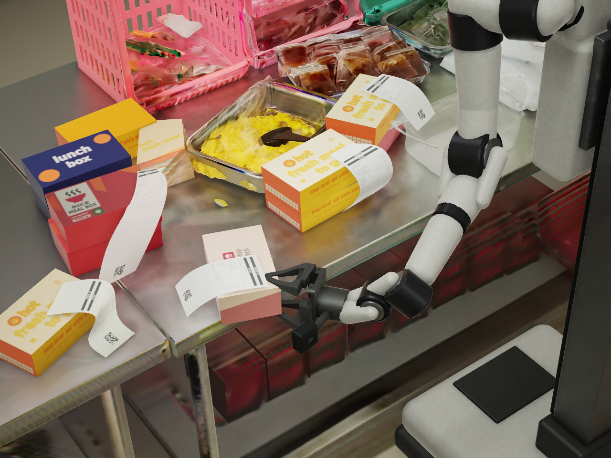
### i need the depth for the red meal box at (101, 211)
6.3 ft.

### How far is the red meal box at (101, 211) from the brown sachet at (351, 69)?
2.4 ft.

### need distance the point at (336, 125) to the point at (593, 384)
2.4 ft.

